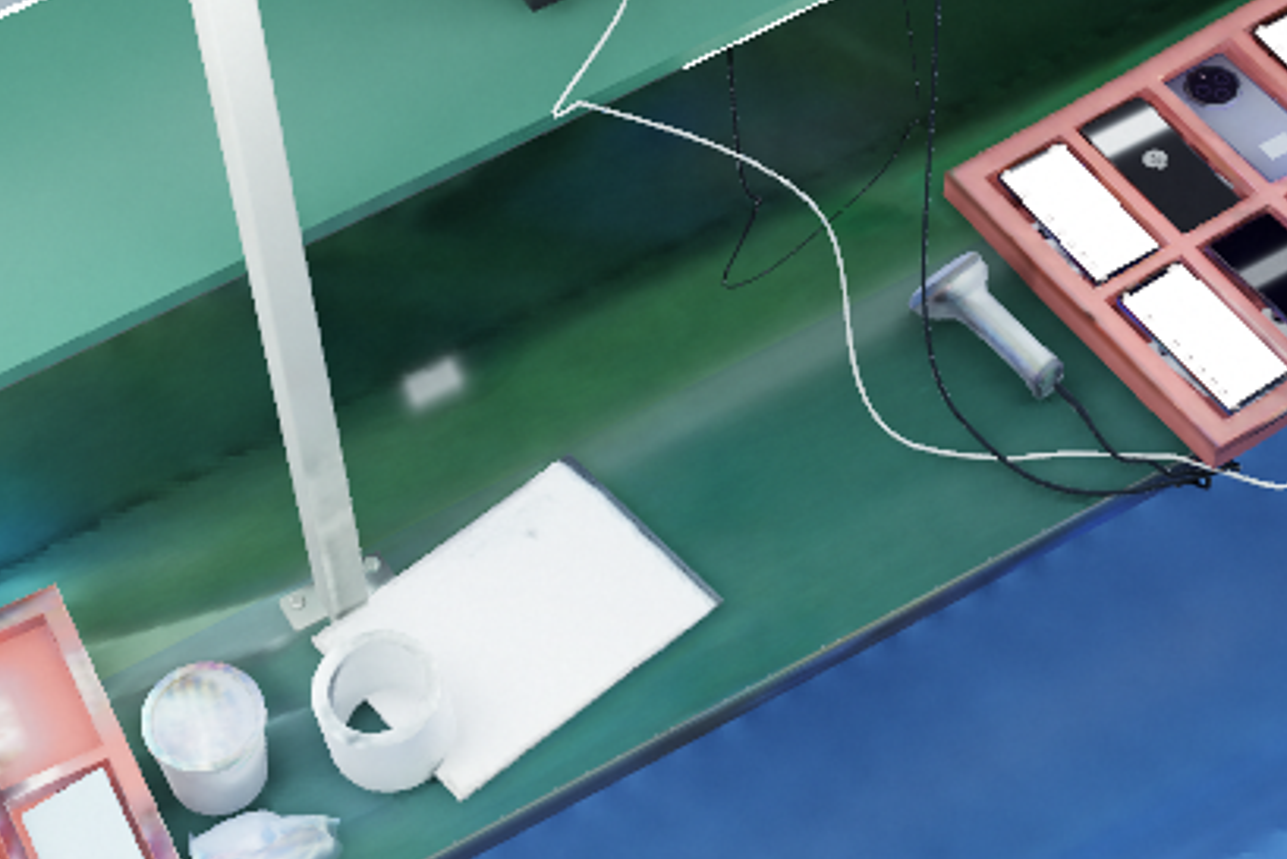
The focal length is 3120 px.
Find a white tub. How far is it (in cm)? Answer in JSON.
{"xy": [215, 734], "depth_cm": 265.2}
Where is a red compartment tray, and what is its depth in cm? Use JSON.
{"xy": [1008, 224], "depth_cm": 298.4}
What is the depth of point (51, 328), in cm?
245.9
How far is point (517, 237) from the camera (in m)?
3.069
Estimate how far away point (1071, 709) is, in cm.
357.0
